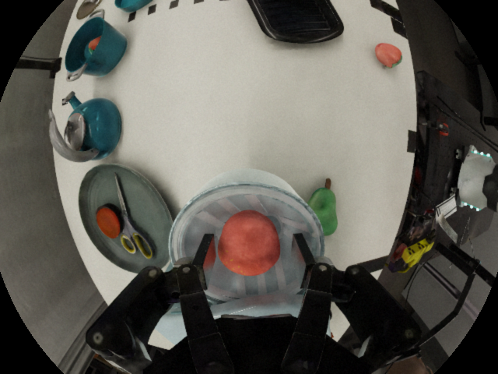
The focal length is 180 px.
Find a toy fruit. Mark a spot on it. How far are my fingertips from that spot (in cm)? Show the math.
Where the fingertips would meet: pixel (253, 242), depth ≈ 13.6 cm
Toy fruit: pixel (251, 231), depth ≈ 11.7 cm
Ahead = object depth − fingertip depth = 11.7 − 13.6 = -1.9 cm
Right of the fingertips ≈ -0.1 cm
Down from the fingertips ≈ -1.4 cm
Distance = √(ahead² + right² + down²) = √((-1.9)² + (-0.1)² + (-1.4)²) = 2.4 cm
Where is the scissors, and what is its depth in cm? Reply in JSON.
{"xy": [131, 231], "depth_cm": 31.3}
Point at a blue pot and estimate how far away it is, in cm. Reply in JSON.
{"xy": [109, 54], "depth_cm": 19.1}
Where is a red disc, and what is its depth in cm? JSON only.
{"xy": [114, 225], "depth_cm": 29.7}
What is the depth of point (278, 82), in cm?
25.8
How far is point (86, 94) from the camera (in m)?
0.244
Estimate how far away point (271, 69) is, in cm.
25.1
